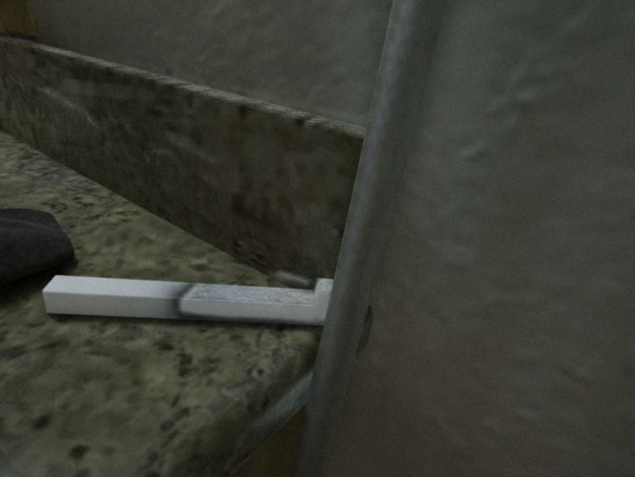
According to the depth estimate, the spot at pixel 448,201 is 6.2 in from the camera.
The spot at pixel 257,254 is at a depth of 7.9 in.
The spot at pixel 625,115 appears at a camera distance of 4.7 in.
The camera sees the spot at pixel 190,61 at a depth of 8.7 in.
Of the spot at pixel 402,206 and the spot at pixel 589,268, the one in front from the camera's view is the spot at pixel 589,268.
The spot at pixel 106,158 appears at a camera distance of 10.3 in.
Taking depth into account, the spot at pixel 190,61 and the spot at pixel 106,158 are 3.6 in apart.
